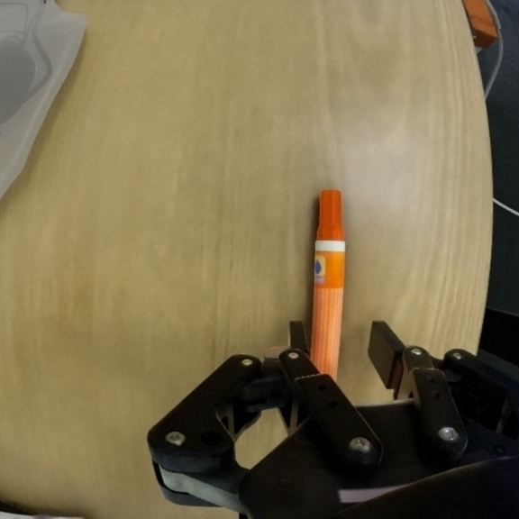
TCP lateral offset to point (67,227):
6.7 inches to the left
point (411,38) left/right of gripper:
Right
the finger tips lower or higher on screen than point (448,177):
Lower
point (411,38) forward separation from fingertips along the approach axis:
1.9 inches
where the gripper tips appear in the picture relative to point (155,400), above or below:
Above
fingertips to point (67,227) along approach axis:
0.7 inches
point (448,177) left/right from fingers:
3.1 inches to the right
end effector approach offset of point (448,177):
1.2 inches
